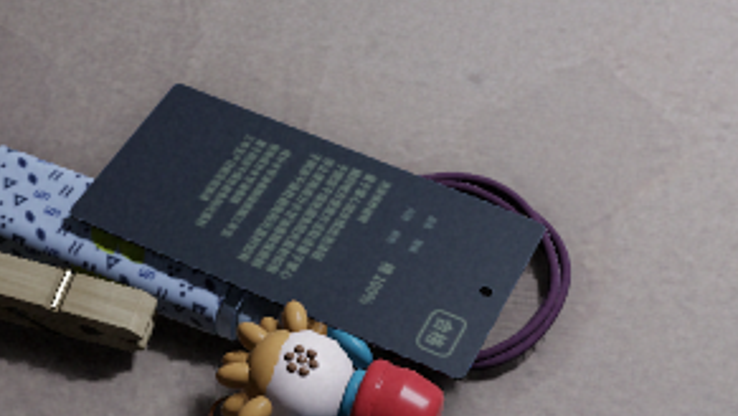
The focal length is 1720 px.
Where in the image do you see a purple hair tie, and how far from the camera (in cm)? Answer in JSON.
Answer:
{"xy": [528, 336], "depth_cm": 38.6}

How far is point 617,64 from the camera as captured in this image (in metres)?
0.436

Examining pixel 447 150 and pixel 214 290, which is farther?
pixel 447 150

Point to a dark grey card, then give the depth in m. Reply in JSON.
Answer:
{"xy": [323, 229], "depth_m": 0.393}

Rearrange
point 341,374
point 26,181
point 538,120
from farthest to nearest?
point 538,120, point 26,181, point 341,374

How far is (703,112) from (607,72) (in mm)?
26

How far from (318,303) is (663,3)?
0.438ft

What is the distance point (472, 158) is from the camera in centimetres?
41.9

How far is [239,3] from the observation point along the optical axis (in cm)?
44.6

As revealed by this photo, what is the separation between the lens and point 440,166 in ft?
1.371

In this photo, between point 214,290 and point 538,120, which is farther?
point 538,120

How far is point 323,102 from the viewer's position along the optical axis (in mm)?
428

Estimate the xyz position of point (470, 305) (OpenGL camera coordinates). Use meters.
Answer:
(0.022, -0.022, -0.381)

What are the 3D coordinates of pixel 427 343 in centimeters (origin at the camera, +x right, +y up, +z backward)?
(1.3, -2.9, -37.3)

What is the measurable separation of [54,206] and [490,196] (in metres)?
0.102

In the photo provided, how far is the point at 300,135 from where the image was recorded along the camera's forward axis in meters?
0.414

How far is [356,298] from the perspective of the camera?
380 mm

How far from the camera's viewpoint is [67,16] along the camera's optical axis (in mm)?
443
